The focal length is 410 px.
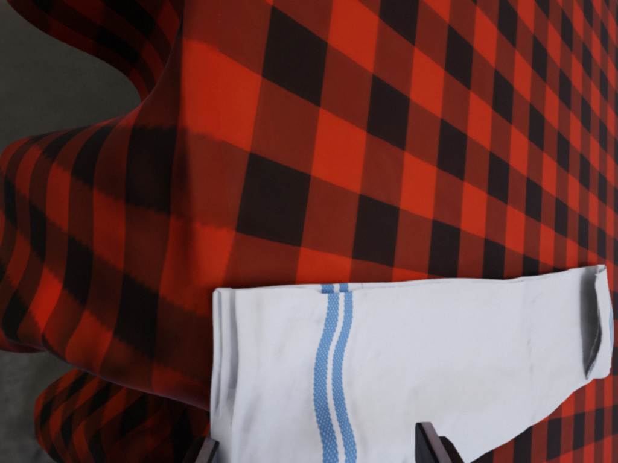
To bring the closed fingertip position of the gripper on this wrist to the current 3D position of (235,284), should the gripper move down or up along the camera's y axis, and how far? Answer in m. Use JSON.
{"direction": "up", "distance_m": 0.070}

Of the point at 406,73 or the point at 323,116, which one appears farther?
the point at 406,73

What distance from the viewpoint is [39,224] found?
31.8cm

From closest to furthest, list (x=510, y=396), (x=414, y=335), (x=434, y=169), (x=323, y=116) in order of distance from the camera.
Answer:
(x=323, y=116), (x=414, y=335), (x=434, y=169), (x=510, y=396)

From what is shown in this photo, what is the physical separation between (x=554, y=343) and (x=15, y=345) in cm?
52.2

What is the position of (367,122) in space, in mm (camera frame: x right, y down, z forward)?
(37, -69, 261)

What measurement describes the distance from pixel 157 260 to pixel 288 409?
97mm

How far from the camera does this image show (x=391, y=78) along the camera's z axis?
0.279 m

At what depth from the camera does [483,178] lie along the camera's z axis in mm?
360

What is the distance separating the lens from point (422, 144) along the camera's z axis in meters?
0.300

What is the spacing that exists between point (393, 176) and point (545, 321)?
263 millimetres

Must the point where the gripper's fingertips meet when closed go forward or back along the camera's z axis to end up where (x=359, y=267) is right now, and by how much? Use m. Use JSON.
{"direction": "forward", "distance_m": 0.048}

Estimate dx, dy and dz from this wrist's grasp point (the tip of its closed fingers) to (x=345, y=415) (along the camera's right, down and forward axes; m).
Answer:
(0.015, 0.006, 0.024)

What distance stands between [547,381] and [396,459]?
0.839 feet

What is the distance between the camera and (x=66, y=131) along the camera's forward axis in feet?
1.110

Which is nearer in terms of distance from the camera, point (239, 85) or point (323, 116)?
point (239, 85)

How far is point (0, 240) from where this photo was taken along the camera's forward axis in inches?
15.63

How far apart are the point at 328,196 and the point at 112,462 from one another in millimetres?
420

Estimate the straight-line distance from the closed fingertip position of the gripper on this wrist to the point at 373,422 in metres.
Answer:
0.048

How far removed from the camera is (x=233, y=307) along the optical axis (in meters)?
0.179

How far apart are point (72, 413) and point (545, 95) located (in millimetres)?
726

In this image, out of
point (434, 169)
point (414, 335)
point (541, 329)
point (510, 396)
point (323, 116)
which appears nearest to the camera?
point (323, 116)

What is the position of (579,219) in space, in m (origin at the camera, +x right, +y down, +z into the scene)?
(0.342, -0.016, 0.524)

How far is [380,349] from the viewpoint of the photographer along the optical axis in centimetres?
25.5

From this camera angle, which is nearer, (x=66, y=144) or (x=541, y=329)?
(x=66, y=144)

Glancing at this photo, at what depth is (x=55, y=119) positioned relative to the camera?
794 mm

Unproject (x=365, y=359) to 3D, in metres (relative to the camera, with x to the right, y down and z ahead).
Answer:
(0.033, 0.076, 0.245)
